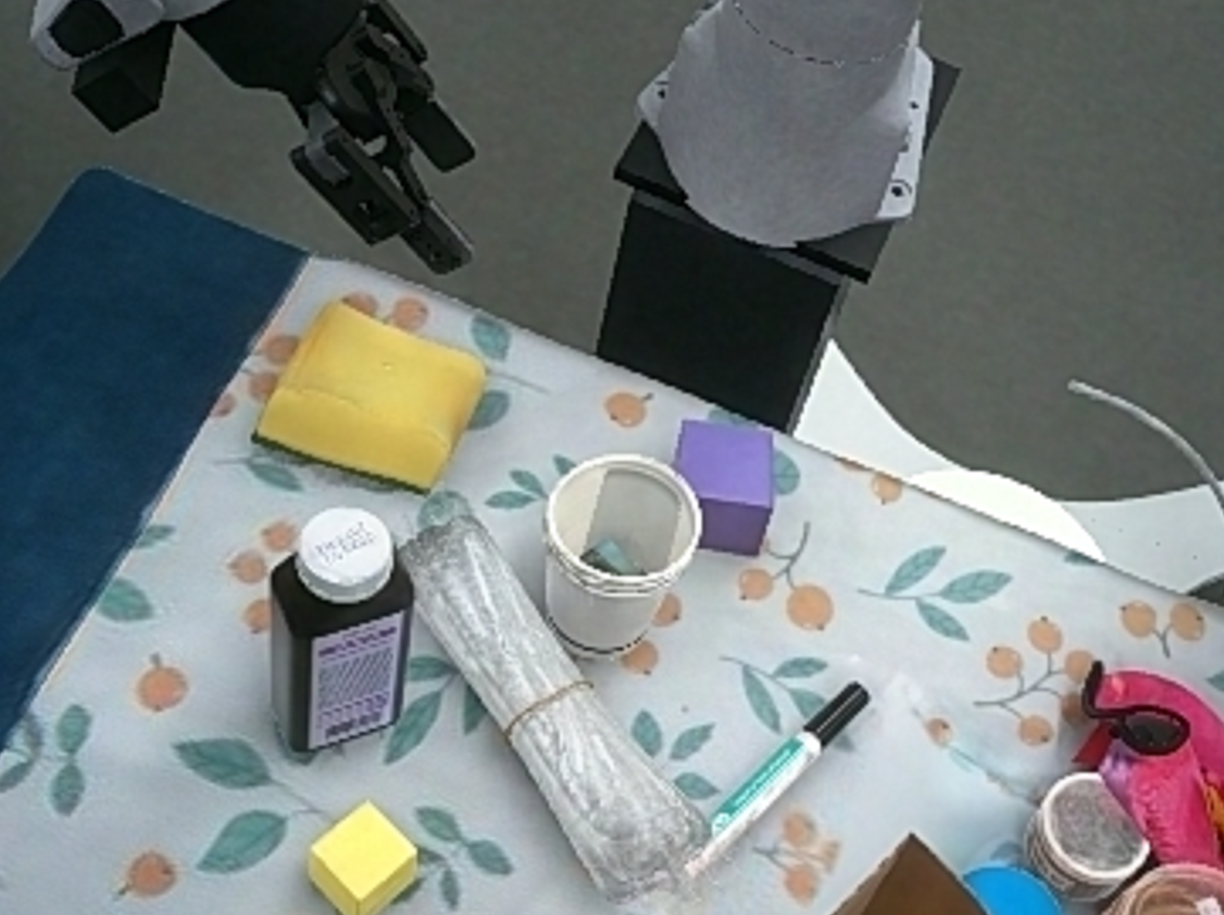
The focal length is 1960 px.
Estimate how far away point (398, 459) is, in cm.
104.1
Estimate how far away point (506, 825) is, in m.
0.96
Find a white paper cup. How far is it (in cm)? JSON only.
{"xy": [578, 621], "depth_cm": 98.9}
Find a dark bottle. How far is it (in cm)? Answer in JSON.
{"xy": [340, 679], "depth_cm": 90.4}
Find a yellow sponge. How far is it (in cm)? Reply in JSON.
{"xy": [337, 411], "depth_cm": 103.3}
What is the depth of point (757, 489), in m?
1.04
